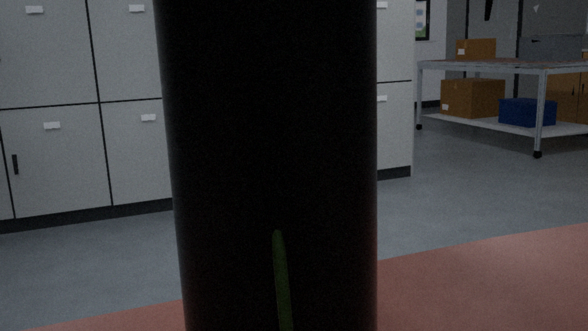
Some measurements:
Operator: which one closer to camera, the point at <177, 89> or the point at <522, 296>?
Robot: The point at <177, 89>.
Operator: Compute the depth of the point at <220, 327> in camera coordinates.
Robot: Roughly 0.174 metres.
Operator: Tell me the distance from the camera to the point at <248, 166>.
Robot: Roughly 0.156 metres.
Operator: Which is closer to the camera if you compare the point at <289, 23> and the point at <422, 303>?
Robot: The point at <289, 23>.
